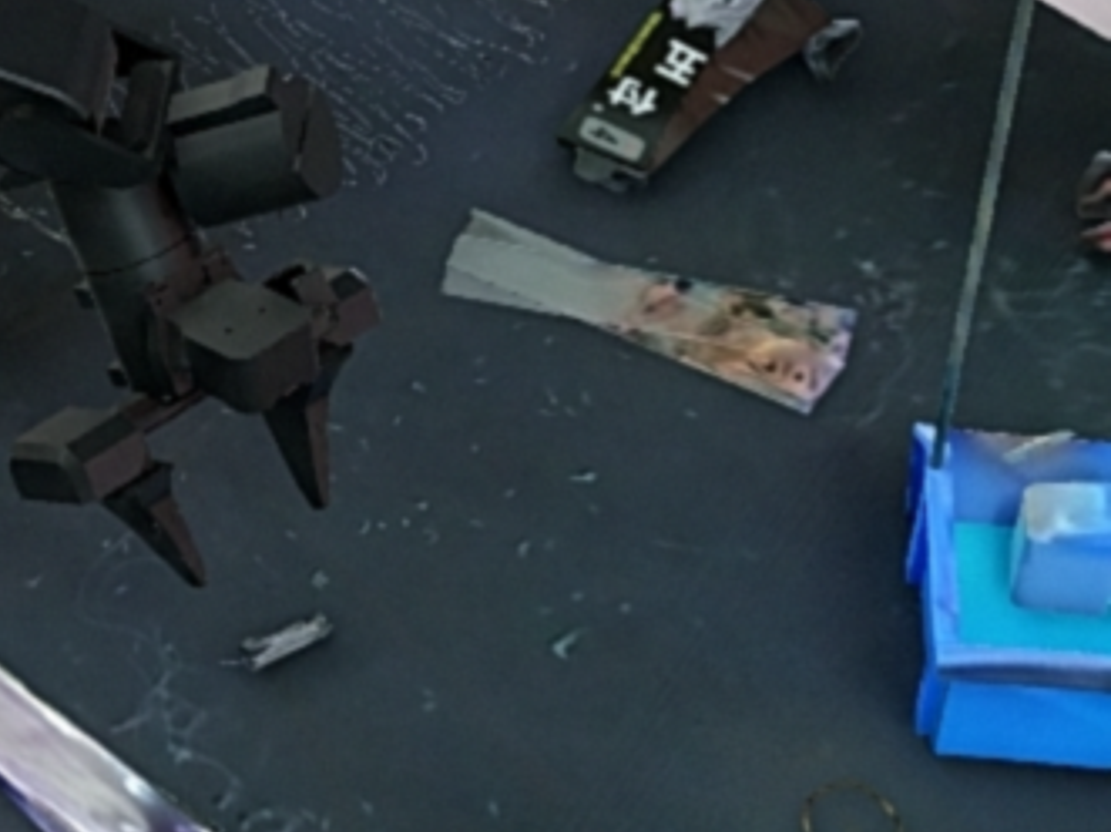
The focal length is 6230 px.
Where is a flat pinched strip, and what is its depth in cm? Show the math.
Location: (528, 256)
Edge pixels: (459, 238), (825, 386)
Span in the image = √((825 − 459)² + (386 − 238)²) = 395 px
Real span ≈ 19.8 cm
Distance = focal length × real span ÷ span in the image = 6230 × 19.8 ÷ 395 = 312.3 cm
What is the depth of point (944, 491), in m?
2.889
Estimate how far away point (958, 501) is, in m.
2.980
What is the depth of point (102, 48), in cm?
278.1
